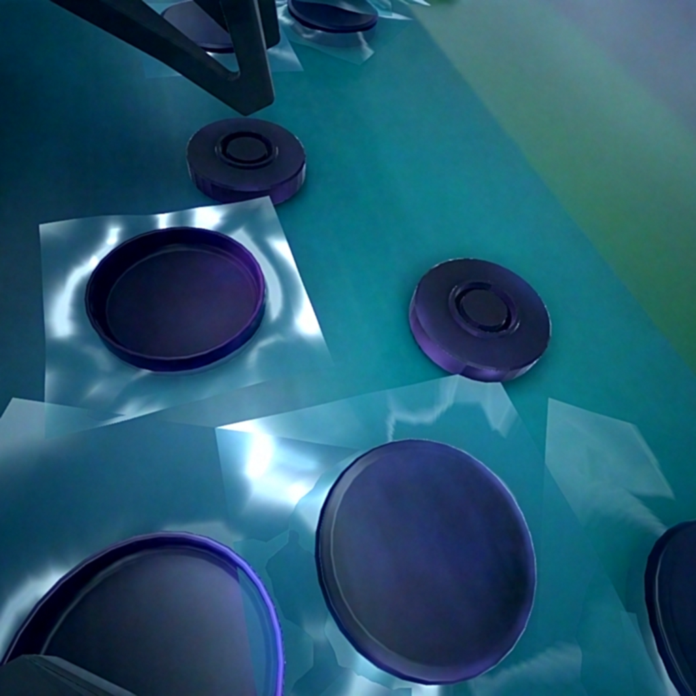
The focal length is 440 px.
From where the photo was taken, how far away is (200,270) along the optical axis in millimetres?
175

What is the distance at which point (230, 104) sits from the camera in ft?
0.546

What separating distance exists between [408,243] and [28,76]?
223 mm

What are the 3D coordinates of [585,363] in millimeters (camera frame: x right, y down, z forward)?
(97, 6, 179)

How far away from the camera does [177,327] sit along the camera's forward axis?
0.160m

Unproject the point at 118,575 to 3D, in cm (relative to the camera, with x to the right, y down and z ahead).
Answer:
(-6.2, 6.1, 11.8)

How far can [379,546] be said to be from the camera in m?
0.121

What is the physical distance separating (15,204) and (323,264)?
0.433 feet

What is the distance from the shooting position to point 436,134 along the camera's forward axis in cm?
25.4

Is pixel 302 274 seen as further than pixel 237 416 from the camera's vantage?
Yes

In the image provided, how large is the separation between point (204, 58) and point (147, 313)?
9.1 centimetres

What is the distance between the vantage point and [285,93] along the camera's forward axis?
257 mm

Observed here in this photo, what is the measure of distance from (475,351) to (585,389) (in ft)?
0.165

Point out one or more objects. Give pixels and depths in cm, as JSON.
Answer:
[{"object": "shallow black disc", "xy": [183, 330], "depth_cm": 16.0}, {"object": "dark round disc", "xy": [262, 153], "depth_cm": 20.4}]

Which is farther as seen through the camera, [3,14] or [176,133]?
[3,14]

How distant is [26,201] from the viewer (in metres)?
0.188

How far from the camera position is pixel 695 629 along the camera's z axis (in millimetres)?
119

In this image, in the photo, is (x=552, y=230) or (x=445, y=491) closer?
(x=445, y=491)
